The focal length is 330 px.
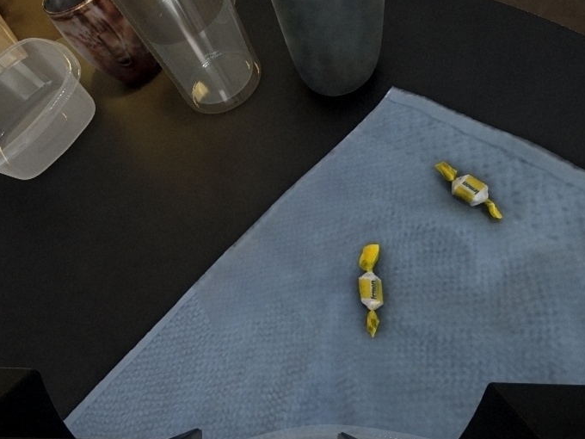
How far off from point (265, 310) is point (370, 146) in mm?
158

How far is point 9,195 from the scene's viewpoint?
0.39 meters

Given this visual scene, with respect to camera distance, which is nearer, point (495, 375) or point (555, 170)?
point (495, 375)

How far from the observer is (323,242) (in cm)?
25.3

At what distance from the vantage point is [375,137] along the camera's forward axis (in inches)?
11.15

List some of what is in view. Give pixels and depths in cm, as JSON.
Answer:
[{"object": "sweet", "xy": [371, 289], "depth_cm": 22.2}, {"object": "empty clear plastic container", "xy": [17, 123], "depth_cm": 44.3}]

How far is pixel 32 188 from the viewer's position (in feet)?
1.25

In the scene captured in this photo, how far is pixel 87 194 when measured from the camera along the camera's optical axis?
1.163ft

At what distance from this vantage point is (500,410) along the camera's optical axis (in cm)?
4.7

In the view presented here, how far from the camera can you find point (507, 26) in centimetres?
30.1

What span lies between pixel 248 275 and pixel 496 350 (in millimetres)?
171

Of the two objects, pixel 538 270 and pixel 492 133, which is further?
pixel 492 133

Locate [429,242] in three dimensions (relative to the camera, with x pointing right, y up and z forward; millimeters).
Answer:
(96, -16, 234)

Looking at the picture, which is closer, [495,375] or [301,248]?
[495,375]

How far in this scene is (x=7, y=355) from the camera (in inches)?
11.72

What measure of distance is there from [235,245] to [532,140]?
0.24 metres

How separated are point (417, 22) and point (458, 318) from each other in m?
0.28

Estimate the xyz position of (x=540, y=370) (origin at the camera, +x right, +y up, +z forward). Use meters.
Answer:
(0.140, -0.085, 0.191)
